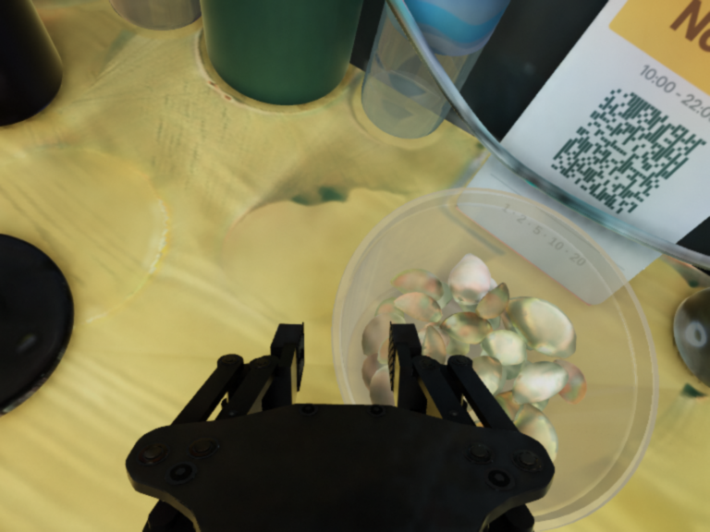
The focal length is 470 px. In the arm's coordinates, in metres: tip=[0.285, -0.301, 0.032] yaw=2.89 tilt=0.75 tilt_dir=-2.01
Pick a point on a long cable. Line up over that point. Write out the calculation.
Long cable: pixel (703, 260)
Where the gripper would land: (339, 349)
Gap right in the picture ~ 0.186 m
Gap up in the picture ~ 0.053 m
Picture right, in the arm's axes = (cos(yaw), sin(yaw)) = (cos(2.89), sin(2.89)) = (-0.969, 0.249)
Picture up, in the arm's axes = (-sin(yaw), cos(yaw)) = (-0.249, -0.969)
Move = gap right * picture right + gap up * picture up = 0.186 * (-0.969, 0.249) + 0.053 * (-0.249, -0.969) = (-0.193, -0.005) m
Goal = tip + move = (0.285, -0.301) + (-0.193, -0.005) = (0.092, -0.306) m
Distance to move = sqrt((-0.193)**2 + (-0.005)**2) = 0.193 m
Lined up to begin with (within 0.02 m)? 0.193 >= 0.02, so no
